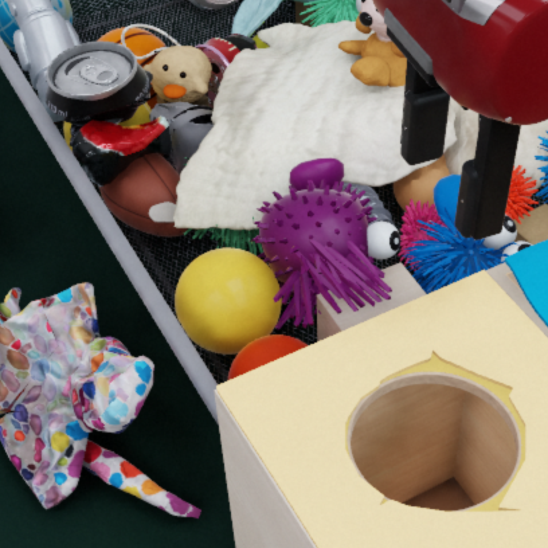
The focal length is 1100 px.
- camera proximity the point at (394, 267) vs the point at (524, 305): the point at (524, 305)
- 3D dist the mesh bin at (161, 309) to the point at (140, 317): 0.11 metres
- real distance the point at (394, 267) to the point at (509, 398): 0.20 metres
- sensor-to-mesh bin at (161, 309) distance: 0.55 metres
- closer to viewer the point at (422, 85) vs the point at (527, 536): the point at (527, 536)
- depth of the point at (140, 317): 0.66 metres
